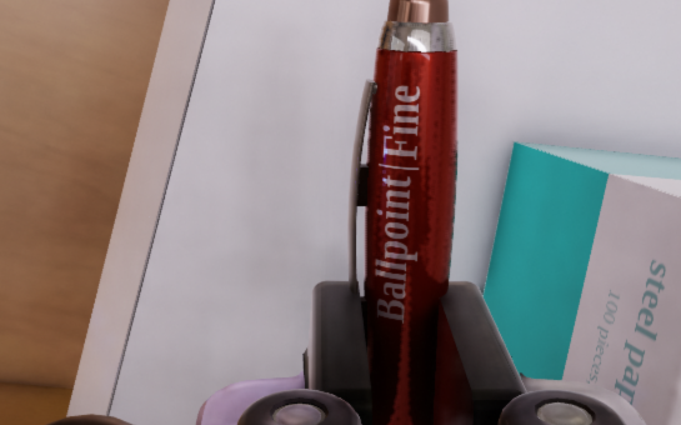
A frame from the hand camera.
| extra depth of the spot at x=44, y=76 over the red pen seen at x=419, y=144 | 17.9 cm |
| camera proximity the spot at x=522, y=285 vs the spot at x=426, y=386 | the spot at x=426, y=386 |
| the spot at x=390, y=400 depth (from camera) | 11.8 cm |
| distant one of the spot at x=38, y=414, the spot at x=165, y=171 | the spot at x=38, y=414 |
